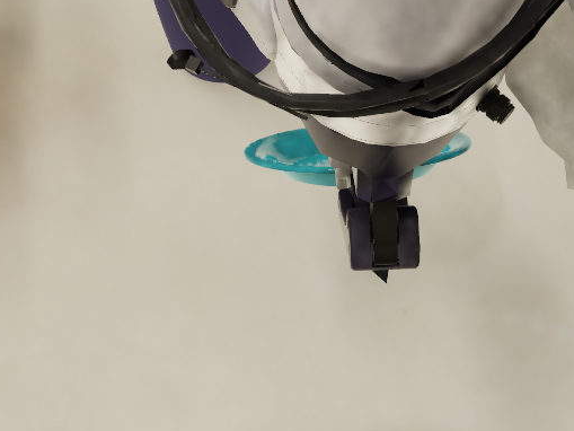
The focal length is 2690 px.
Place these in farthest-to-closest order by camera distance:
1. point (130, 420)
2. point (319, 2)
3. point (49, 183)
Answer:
1. point (49, 183)
2. point (130, 420)
3. point (319, 2)

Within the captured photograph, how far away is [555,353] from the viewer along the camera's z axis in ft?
3.935

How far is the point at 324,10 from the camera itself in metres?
0.844

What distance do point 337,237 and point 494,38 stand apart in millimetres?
408

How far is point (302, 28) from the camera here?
89.0 centimetres

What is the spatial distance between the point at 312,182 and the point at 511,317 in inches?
4.97

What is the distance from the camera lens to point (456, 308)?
3.993ft

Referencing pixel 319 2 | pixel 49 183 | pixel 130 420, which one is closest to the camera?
pixel 319 2

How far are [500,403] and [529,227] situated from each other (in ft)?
0.341

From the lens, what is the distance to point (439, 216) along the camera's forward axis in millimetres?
1254

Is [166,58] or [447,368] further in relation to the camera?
[166,58]

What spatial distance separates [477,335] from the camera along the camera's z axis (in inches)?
47.51

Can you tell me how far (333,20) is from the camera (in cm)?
84.6

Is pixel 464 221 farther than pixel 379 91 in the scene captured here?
Yes

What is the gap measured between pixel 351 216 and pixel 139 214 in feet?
0.804

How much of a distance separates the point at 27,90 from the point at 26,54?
2.5cm

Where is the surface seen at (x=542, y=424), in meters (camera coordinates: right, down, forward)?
(0.112, 0.091, 1.174)

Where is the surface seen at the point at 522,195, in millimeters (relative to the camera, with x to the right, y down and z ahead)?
(110, -9, 1262)

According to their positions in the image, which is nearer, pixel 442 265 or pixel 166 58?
pixel 442 265

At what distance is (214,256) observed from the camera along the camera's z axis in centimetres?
123.9

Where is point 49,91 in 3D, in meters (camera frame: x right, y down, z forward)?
(-0.116, -0.060, 1.309)

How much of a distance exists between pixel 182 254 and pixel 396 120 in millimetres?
337

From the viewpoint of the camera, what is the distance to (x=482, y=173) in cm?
127.1
